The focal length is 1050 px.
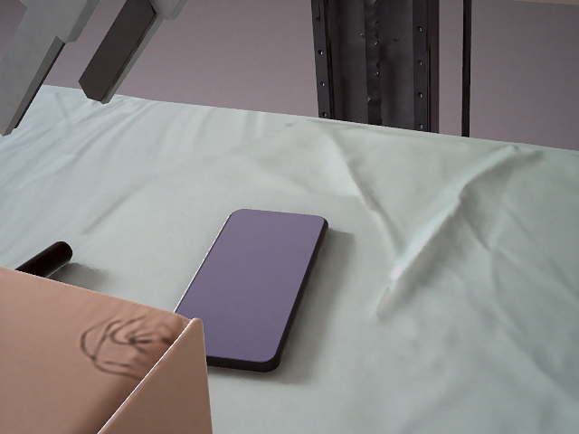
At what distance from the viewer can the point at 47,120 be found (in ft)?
2.75

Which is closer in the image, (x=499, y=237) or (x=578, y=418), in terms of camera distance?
(x=578, y=418)

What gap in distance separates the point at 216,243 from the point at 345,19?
63.0 cm

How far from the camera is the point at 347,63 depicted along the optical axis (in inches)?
49.21

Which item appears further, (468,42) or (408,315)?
(468,42)

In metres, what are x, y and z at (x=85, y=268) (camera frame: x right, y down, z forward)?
(-0.127, 0.032, 0.655)

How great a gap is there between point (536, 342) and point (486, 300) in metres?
0.04

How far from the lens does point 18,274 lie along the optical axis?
464 millimetres

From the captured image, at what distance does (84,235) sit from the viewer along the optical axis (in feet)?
2.26

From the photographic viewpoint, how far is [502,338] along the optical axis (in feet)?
1.86

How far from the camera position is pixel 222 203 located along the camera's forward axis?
2.327ft

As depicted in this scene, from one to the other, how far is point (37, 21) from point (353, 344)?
0.964ft

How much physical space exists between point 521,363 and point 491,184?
17.8cm

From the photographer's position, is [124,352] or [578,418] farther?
[578,418]

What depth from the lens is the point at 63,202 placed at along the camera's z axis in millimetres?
726

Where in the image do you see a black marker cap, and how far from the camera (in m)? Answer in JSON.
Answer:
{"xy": [40, 266], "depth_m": 0.636}

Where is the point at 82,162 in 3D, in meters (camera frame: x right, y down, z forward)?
(-0.153, -0.040, 0.775)

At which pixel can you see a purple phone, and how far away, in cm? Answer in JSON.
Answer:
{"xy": [251, 250], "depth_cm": 64.3}

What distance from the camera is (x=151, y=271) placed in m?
0.65
